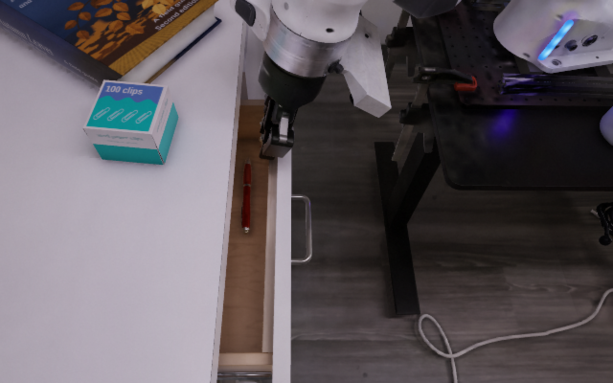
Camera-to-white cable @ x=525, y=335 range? ~127 cm.
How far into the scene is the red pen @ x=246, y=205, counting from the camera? ~64 cm.
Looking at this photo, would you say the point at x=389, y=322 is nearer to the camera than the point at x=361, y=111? Yes.
